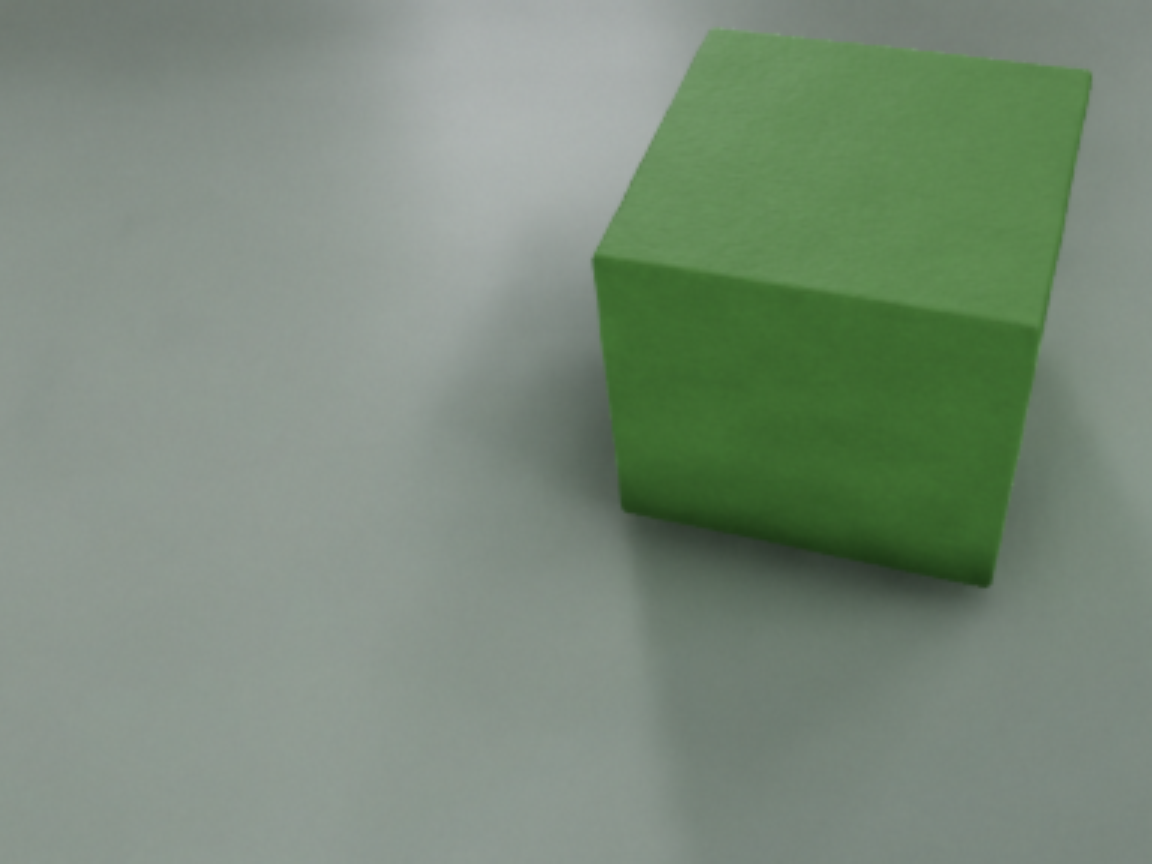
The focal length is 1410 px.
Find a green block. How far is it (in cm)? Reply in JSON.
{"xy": [838, 217], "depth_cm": 11.2}
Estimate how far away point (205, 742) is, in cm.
12.1
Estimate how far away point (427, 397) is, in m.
0.147
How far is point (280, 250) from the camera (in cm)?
16.5
